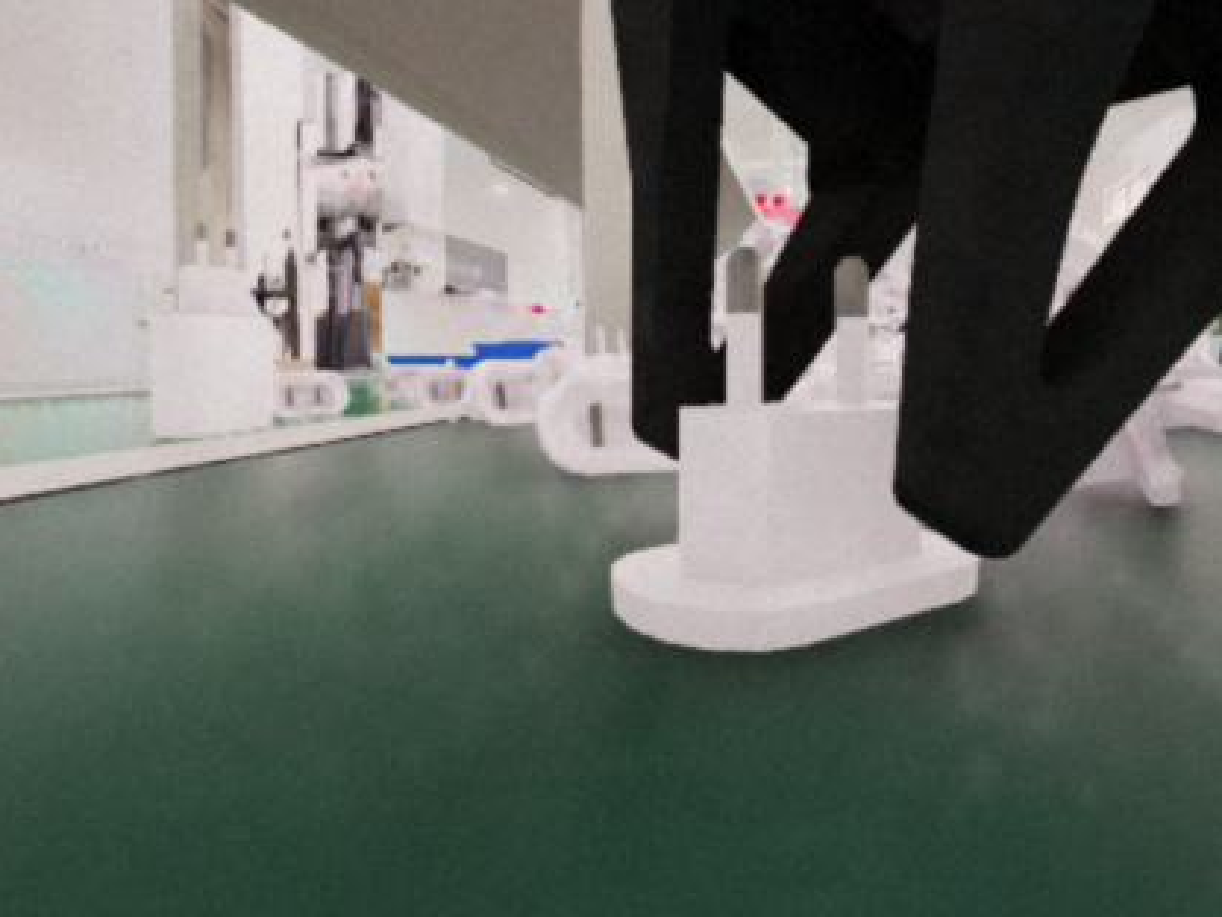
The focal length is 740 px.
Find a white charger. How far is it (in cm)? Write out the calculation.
Position in the image: (215, 383)
Opposite edges: (153, 376), (272, 376)
Apparent size = 272 - 153 = 119 px
Real size ~ 4.6 cm
Depth = focal length * real size / apparent size = 740 * 4.6 / 119 = 28.6 cm
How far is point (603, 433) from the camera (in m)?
0.181
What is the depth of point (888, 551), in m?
0.083
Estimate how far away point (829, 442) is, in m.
0.079
